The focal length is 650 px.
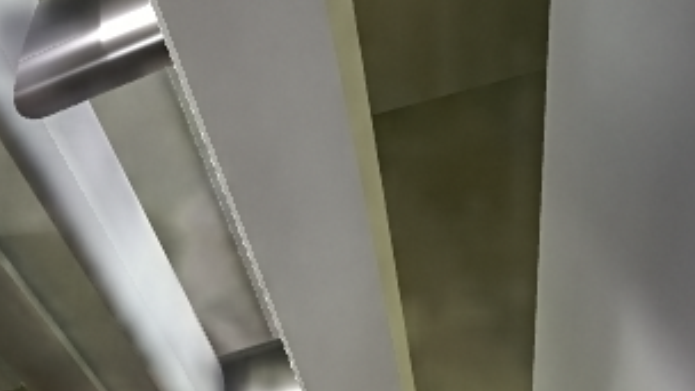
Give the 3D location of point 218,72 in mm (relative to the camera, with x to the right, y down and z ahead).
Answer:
(-10, -10, 51)

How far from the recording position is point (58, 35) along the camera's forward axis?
0.062m

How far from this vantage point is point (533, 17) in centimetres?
112.5

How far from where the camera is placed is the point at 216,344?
539mm

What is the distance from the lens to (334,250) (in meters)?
0.068

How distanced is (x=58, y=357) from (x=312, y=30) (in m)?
0.527

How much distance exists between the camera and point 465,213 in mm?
984

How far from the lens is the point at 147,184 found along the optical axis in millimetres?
411

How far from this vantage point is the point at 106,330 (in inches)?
19.76

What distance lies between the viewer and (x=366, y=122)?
0.370 m

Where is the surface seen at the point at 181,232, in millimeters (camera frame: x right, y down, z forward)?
(-118, 26, 446)

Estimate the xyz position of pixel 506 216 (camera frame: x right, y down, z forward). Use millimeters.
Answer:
(207, 29, 971)

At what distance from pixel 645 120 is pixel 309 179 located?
1.02 inches

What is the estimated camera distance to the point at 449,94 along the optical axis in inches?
46.76
